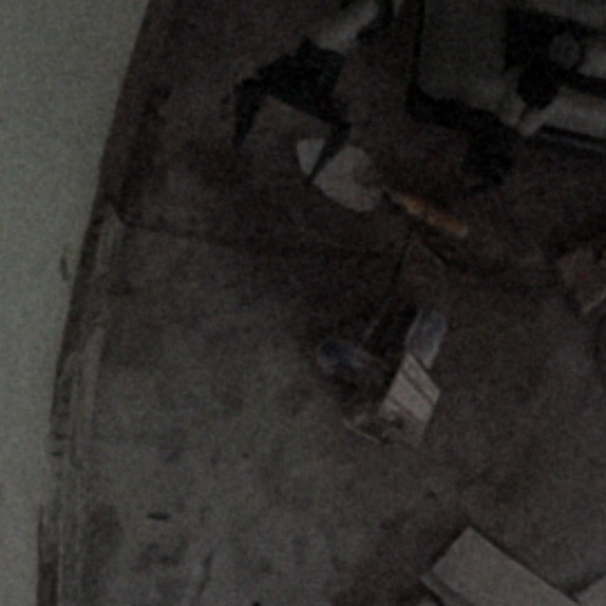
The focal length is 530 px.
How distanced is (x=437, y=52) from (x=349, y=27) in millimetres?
344

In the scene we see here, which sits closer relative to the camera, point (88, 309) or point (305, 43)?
point (305, 43)

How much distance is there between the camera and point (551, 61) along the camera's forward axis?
0.57 meters

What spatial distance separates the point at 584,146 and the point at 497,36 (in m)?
0.26

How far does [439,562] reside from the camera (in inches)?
29.86

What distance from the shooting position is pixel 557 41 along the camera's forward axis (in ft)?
1.83

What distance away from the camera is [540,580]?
75.0 cm

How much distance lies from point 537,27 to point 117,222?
792 mm

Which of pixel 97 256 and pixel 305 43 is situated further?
pixel 97 256

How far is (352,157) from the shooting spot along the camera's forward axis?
2.956 ft

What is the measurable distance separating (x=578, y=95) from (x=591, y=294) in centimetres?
35.3

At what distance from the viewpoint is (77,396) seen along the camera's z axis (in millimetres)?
722

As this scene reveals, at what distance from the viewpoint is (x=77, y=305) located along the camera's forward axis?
72.3 cm

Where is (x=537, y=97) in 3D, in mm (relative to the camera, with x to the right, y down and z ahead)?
(316, -262, 620)

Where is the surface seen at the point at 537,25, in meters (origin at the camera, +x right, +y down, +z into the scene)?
(0.413, -0.464, 0.764)

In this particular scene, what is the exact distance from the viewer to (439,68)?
0.75 meters
